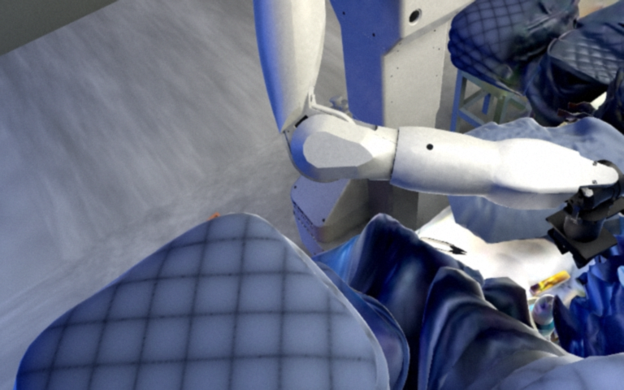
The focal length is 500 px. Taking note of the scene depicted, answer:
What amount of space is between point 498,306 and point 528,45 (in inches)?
48.55

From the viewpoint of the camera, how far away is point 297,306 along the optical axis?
0.510 m

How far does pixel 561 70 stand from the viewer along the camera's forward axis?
1.521m

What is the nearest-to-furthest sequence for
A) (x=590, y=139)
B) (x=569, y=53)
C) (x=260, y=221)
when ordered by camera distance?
(x=260, y=221) → (x=590, y=139) → (x=569, y=53)

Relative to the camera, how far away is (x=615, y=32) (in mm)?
1566

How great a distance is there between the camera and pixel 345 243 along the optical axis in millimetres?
900

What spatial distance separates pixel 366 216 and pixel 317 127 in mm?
1041

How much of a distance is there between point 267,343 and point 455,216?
2.156 feet

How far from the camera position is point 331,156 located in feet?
2.568

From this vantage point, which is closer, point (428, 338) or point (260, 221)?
point (260, 221)

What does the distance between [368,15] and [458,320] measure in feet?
2.035

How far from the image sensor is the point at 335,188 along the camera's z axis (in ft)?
5.519

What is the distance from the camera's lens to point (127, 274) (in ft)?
1.913

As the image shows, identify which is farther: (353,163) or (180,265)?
(353,163)

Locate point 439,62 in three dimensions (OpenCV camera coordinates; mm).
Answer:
(297, -309, 1163)

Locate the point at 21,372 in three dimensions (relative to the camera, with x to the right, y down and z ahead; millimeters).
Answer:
(-297, 181, 511)

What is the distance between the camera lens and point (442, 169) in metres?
0.770
